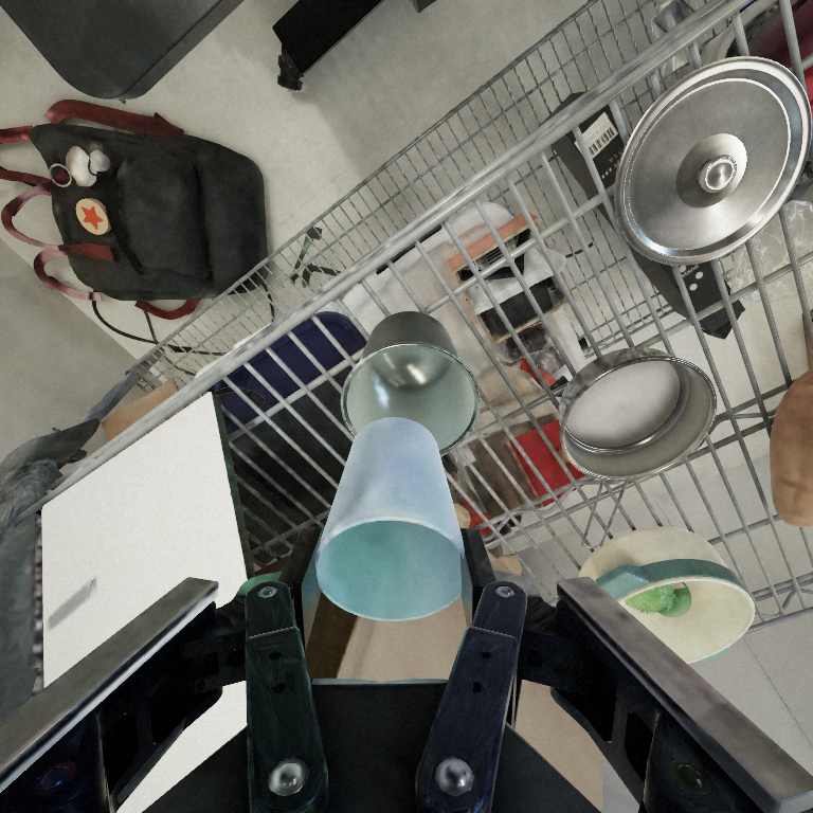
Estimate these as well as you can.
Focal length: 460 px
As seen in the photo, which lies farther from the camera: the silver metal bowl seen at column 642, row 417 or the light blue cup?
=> The silver metal bowl, it's more distant.
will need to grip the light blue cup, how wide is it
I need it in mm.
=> About 44 mm, judging by the image.
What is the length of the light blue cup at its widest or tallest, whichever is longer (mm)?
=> 79 mm or so.
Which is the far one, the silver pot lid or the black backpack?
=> The black backpack sits farther back.
